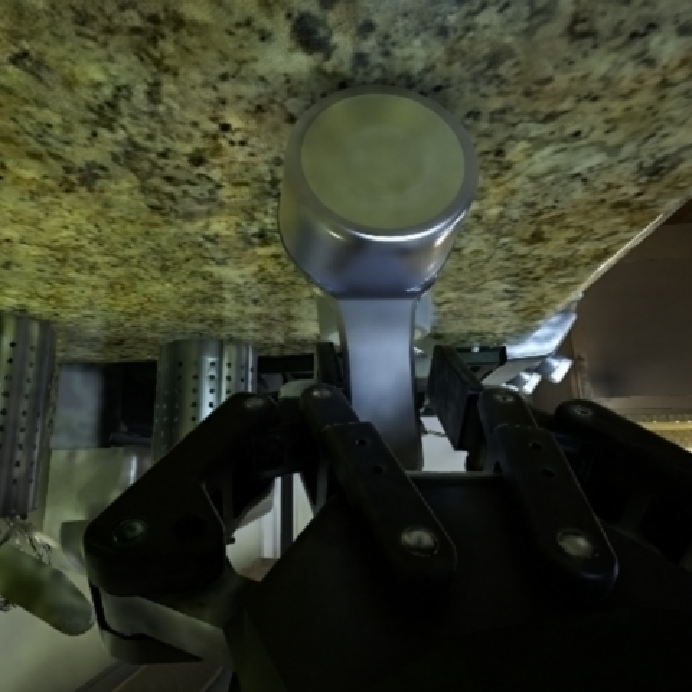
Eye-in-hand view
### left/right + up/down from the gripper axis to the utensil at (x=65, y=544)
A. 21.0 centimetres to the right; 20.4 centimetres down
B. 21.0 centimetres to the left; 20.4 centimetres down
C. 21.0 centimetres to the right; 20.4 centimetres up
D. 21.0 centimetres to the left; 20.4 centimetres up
B

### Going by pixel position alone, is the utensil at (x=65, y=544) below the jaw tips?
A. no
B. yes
B

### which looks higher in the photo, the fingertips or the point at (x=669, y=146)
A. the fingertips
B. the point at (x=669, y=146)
B

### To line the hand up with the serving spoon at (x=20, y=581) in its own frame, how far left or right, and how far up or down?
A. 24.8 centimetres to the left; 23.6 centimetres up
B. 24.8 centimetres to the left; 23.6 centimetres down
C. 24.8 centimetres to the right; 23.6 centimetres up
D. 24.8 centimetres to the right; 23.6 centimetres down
B

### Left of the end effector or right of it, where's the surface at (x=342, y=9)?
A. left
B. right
A

